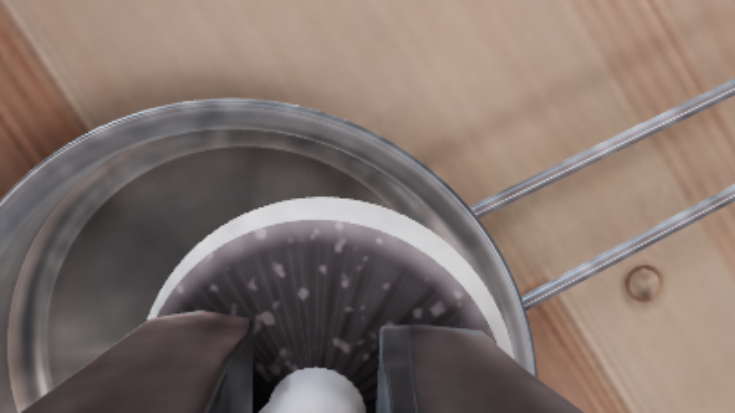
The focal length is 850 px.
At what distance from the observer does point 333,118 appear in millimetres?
132

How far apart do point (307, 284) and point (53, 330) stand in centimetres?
8.9

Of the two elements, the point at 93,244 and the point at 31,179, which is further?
the point at 93,244

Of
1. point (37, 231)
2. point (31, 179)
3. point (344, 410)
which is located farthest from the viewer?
point (37, 231)

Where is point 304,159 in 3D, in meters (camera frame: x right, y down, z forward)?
(-0.012, -0.009, 0.162)

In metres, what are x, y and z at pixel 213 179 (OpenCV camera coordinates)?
(-0.030, -0.005, 0.161)

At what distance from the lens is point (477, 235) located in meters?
0.137

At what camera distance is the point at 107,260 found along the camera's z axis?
163 mm

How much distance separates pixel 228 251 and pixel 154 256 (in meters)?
0.071

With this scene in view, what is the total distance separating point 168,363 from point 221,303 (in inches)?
0.81

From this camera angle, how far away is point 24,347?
16.3 cm

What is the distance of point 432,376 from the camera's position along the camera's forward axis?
0.076 meters

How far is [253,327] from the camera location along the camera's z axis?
0.096 m

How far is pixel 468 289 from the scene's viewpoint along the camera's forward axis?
9.8 cm

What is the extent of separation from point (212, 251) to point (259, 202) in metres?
0.065

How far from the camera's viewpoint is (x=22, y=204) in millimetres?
132

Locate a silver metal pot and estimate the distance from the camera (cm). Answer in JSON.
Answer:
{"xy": [47, 298], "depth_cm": 16.3}

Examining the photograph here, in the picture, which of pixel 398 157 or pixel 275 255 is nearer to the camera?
pixel 275 255
